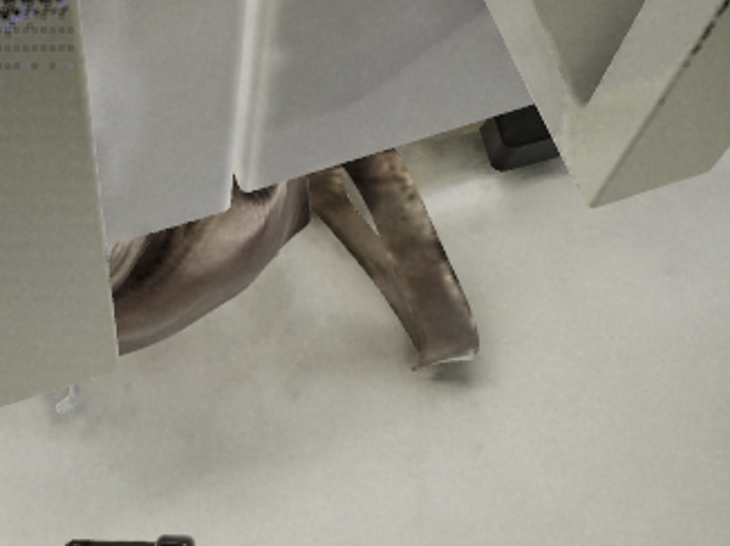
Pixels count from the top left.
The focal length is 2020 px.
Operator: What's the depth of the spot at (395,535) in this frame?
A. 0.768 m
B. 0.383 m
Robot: A
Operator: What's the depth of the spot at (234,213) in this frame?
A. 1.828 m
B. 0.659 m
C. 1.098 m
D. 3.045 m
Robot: B
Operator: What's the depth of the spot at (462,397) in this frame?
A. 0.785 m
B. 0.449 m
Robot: A
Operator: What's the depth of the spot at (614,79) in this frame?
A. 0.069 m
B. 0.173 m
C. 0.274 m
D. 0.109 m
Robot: B
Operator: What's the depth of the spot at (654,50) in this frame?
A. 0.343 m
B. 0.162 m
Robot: B
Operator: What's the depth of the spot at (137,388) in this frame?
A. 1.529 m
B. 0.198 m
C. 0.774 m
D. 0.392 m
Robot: C
